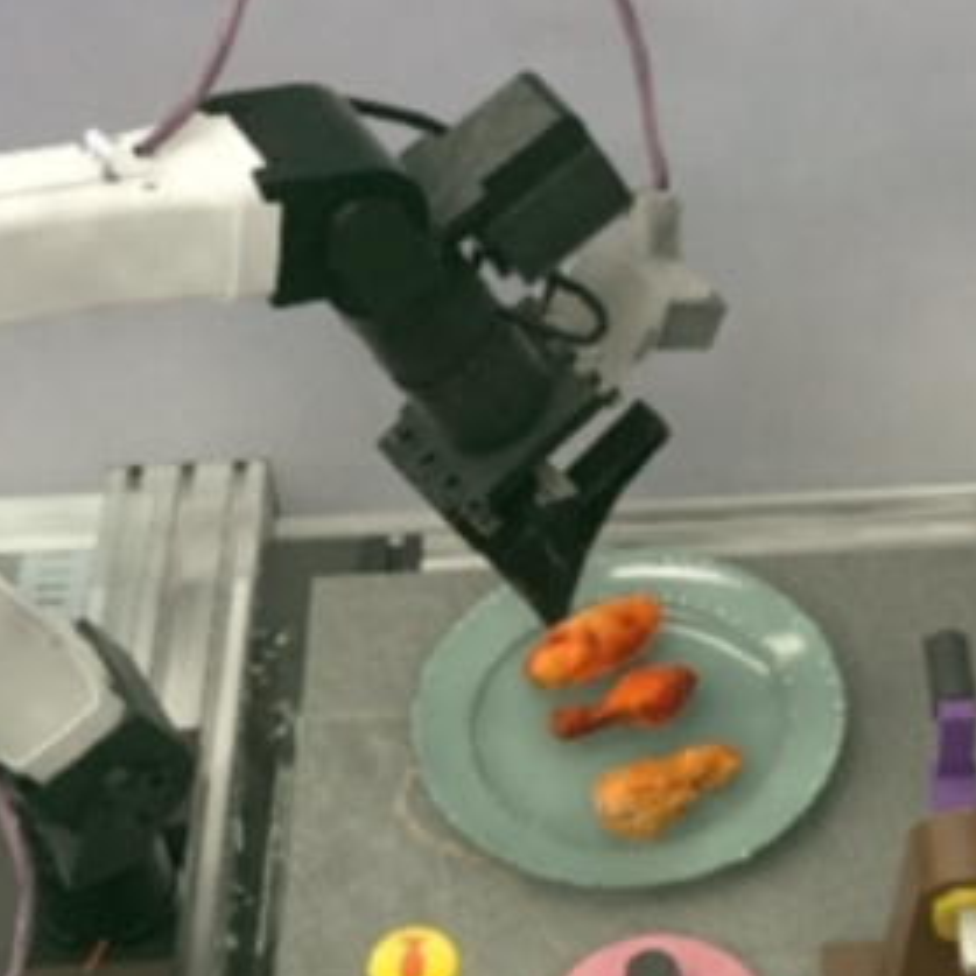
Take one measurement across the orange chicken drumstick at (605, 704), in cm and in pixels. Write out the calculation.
Actual size ≈ 7.6 cm
Opposite edges: (549, 714), (696, 690)
Size in the image = sqrt((696 - 549)^2 + (714 - 690)^2) = 149 px
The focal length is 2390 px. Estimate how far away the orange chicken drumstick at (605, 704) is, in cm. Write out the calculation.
Distance = focal length * actual size / size in the image = 2390 * 7.6 / 149 = 121.9 cm
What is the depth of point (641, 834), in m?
1.184
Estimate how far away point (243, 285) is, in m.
0.910
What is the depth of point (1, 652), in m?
0.978
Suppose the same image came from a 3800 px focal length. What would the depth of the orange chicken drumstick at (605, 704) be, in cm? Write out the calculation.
Distance = focal length * actual size / size in the image = 3800 * 7.6 / 149 = 193.8 cm
